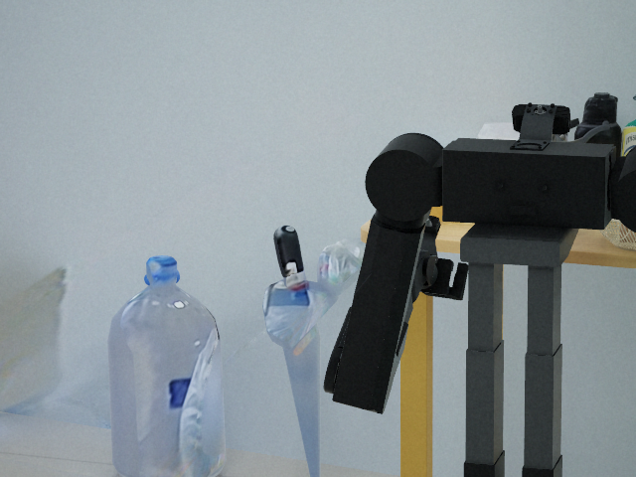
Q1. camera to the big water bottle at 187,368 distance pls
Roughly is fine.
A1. That's 5.6 metres.

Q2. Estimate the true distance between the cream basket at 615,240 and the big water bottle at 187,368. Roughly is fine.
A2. 1.3 metres

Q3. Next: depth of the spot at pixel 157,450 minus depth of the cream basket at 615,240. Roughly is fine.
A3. 0.9 metres farther.

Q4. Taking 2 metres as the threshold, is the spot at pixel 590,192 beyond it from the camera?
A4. yes

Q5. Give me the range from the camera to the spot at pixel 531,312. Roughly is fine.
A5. The camera is 3.8 metres from the spot at pixel 531,312.

